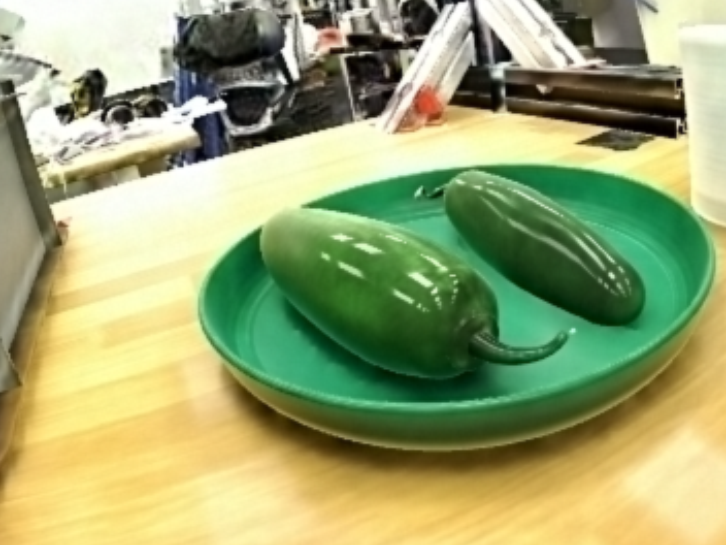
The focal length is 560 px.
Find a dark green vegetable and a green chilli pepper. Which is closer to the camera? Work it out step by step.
Dark green vegetable: at (545, 238), depth ≈ 18.1 cm
Green chilli pepper: at (364, 271), depth ≈ 15.4 cm
Comparison: 15.4 < 18.1
Closer: green chilli pepper
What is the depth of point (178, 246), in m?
0.32
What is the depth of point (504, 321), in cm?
17.4
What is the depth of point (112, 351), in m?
0.21
